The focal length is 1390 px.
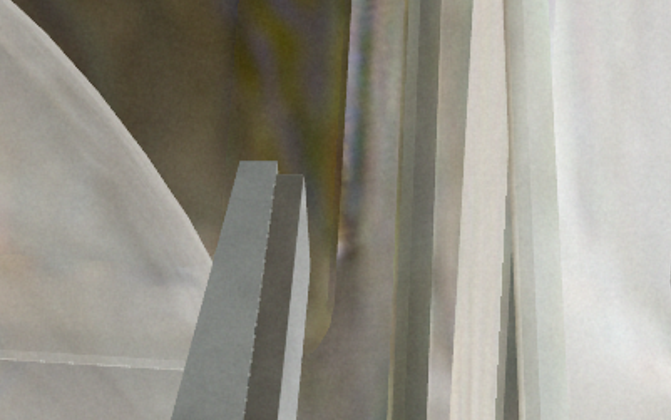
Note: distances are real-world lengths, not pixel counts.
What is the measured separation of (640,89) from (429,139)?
5.9 centimetres

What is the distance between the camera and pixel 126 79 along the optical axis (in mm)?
320

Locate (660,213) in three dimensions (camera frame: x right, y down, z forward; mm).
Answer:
(57, 1, 239)

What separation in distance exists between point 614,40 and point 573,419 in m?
0.068

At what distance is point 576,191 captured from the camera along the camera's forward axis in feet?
0.783

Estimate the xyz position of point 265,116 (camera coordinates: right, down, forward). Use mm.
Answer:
(-16, -21, 316)

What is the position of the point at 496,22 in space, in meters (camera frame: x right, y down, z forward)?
(0.028, -0.033, 0.241)

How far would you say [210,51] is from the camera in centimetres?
32.5

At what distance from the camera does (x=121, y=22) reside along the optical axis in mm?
323

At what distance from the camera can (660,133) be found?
9.56 inches

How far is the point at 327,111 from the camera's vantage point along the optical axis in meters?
0.306

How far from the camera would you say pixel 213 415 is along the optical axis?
125mm

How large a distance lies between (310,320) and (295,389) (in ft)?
0.508

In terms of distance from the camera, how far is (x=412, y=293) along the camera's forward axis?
0.647 ft

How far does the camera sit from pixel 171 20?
325mm

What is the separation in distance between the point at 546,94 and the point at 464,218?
9.7 cm
